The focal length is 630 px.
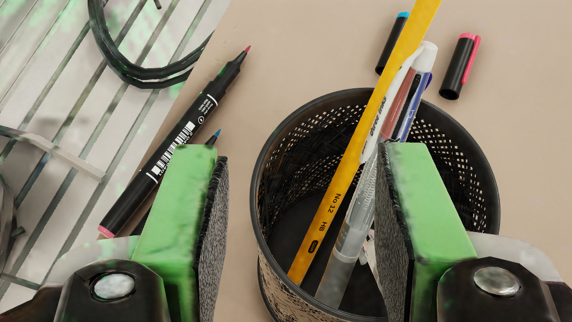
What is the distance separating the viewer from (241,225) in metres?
0.30

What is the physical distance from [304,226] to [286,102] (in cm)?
7.0

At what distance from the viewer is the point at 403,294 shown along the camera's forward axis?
0.274ft

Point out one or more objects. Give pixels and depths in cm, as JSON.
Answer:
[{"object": "black pen", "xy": [109, 221], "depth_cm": 29.2}, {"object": "multicolor pen", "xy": [393, 105], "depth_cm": 21.4}, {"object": "yellow pencil", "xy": [408, 45], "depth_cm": 19.9}]

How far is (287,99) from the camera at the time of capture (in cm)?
33.1

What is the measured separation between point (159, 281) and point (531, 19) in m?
0.33

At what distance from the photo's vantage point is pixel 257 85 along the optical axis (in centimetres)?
33.4

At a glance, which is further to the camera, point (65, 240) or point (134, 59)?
point (134, 59)

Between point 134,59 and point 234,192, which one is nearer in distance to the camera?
point 234,192

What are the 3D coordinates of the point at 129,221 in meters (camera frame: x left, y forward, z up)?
(0.076, 0.303, -0.029)

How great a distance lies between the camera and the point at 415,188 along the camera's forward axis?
0.10 meters

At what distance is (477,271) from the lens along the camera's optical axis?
7.2cm

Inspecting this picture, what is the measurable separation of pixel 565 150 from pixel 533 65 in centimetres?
5.1

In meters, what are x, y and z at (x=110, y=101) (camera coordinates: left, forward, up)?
(0.137, 0.490, 0.047)

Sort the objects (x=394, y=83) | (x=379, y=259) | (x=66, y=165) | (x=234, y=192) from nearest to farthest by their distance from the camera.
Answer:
(x=379, y=259) → (x=394, y=83) → (x=234, y=192) → (x=66, y=165)

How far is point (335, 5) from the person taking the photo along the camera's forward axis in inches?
13.98

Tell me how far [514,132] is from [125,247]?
27.7cm

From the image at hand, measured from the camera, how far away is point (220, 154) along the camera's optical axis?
31.8 cm
